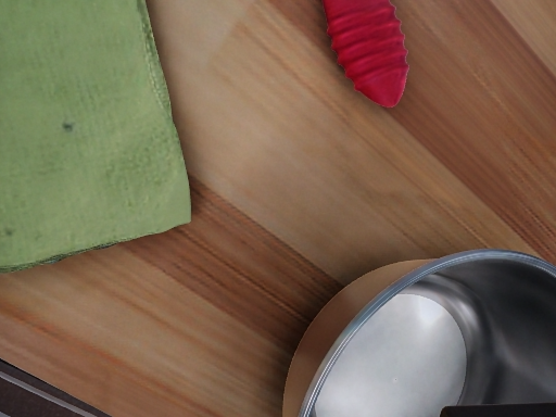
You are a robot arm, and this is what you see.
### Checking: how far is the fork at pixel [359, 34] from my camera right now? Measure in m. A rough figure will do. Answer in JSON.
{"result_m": 0.15}

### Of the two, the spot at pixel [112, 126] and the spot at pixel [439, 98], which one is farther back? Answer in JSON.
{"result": "spot at pixel [439, 98]"}

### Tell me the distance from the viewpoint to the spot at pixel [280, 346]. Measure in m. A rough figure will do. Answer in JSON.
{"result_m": 0.17}

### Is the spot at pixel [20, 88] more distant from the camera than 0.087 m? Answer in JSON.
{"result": true}

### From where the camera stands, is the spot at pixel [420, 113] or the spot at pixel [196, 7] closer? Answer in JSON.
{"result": "spot at pixel [196, 7]"}

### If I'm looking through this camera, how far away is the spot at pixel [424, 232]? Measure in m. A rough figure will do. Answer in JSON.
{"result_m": 0.19}

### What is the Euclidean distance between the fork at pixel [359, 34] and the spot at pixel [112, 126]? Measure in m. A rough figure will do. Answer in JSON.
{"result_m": 0.08}

